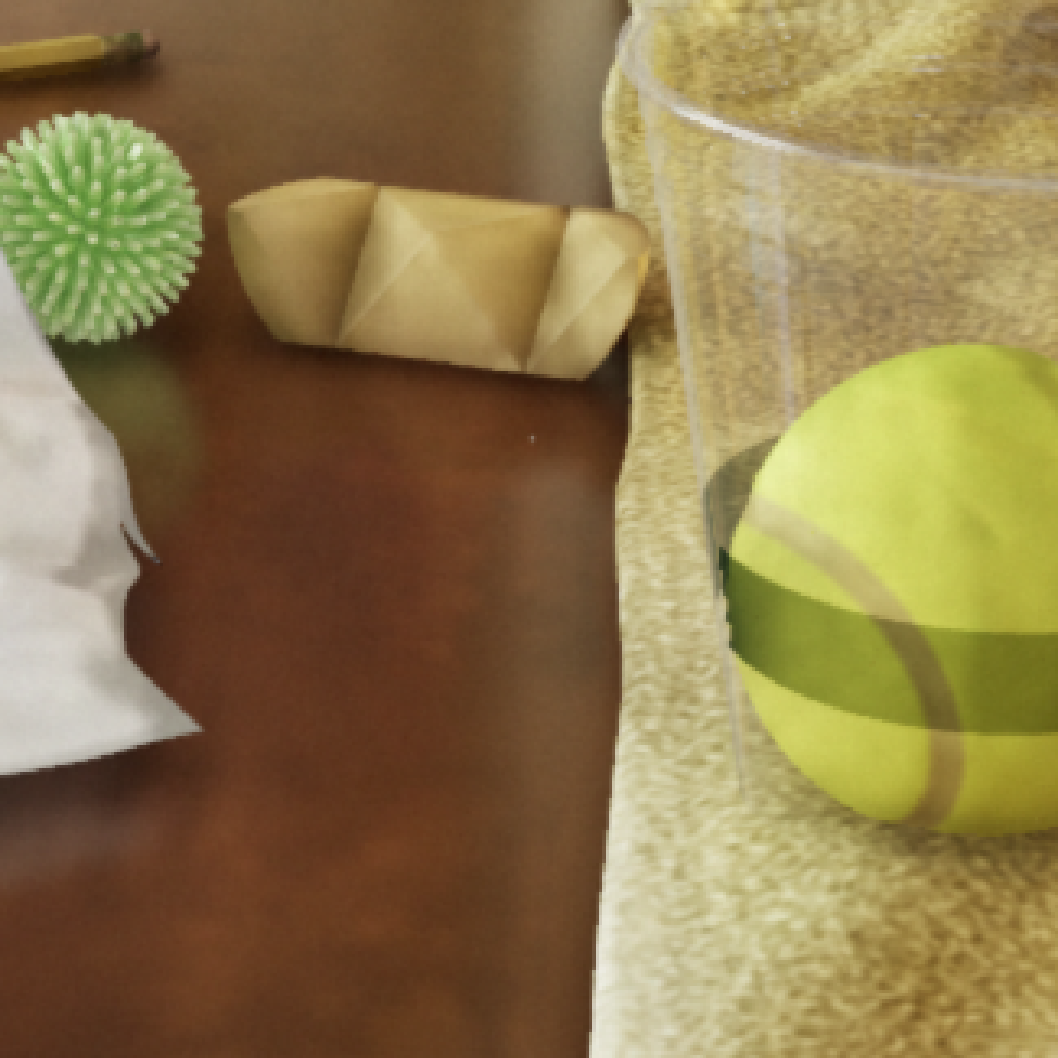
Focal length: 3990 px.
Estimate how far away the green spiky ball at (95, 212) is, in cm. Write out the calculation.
Real size ≈ 3.8 cm
Edges: (56, 114), (136, 315)
Size in pixels = sqrt((136 - 56)^2 + (315 - 114)^2) = 216 px
Distance = focal length * real size / size in pixels = 3990 * 3.8 / 216 = 70.2 cm
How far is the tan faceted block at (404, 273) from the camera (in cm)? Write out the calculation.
Real size ≈ 7.2 cm
Edges: (234, 255), (637, 299)
Size in pixels = sqrt((637 - 234)^2 + (299 - 255)^2) = 405 px
Distance = focal length * real size / size in pixels = 3990 * 7.2 / 405 = 70.9 cm
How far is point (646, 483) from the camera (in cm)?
62.8
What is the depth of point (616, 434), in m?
0.673
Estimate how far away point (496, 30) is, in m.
0.890
